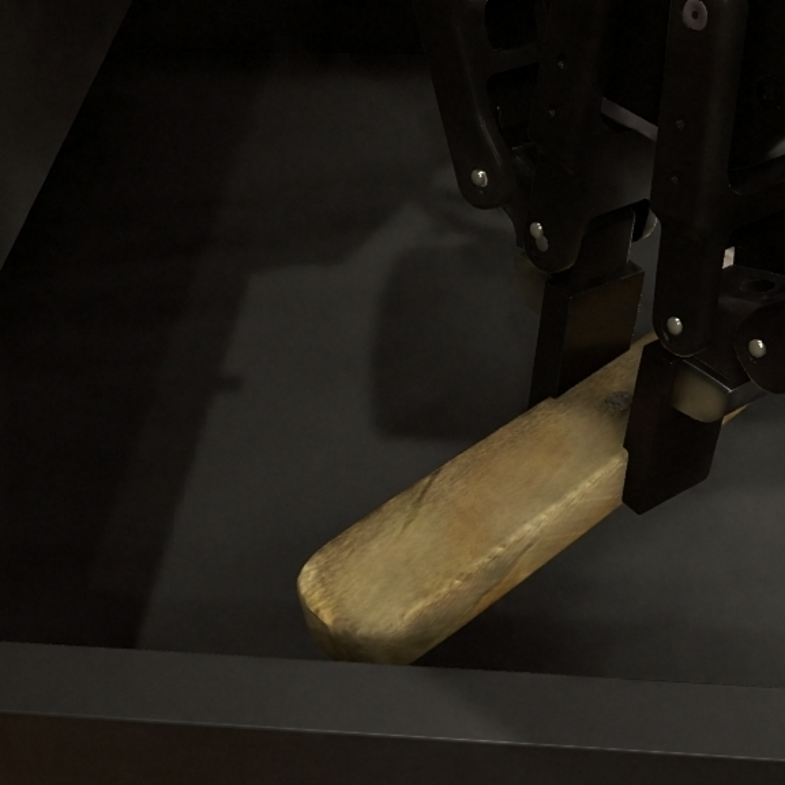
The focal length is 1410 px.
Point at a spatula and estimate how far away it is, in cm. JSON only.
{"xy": [406, 582], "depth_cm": 24.9}
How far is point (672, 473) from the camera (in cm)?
27.5
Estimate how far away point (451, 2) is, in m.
0.26
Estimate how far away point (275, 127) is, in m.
0.42
